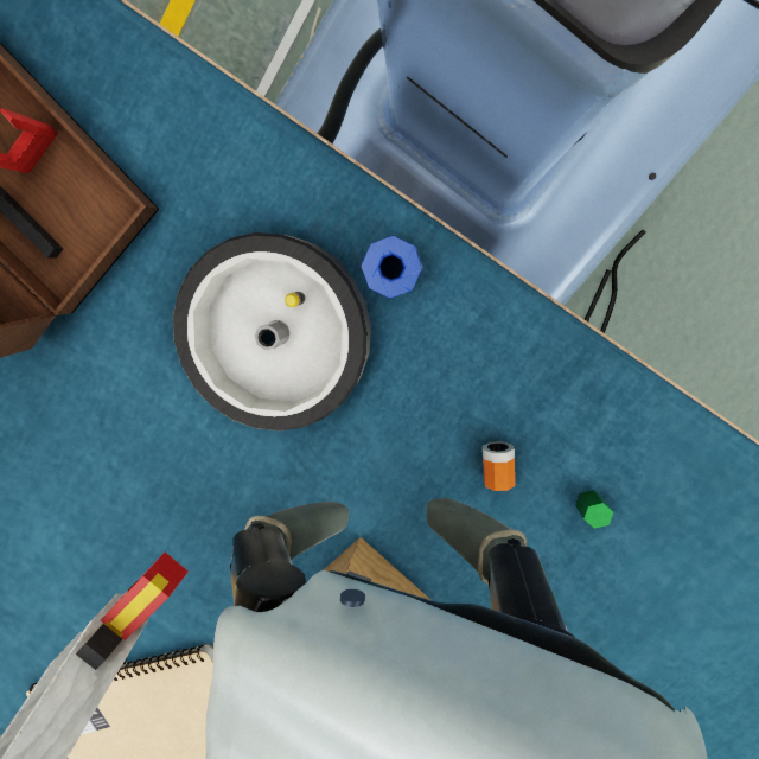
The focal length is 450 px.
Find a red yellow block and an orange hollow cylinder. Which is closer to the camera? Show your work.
Red yellow block: pixel (171, 571), depth ≈ 22.8 cm
Orange hollow cylinder: pixel (496, 465), depth ≈ 33.1 cm
Comparison: 22.8 < 33.1
Closer: red yellow block
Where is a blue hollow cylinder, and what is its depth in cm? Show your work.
Location: (380, 285)
Edge pixels: (378, 292), (404, 240)
Span in the image = √((404 - 378)² + (292 - 240)²) = 58 px
True span ≈ 3.5 cm
Depth = focal length × true span / span in the image = 450 × 3.5 / 58 = 27.2 cm
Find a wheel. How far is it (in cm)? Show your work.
Location: (318, 342)
Edge pixels: (176, 297), (365, 365)
Span in the image = √((365 - 176)² + (365 - 297)²) = 201 px
True span ≈ 14.0 cm
Depth = focal length × true span / span in the image = 450 × 14.0 / 201 = 31.3 cm
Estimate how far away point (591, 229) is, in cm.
79.0
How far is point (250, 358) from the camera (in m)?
0.35
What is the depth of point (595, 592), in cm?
37.4
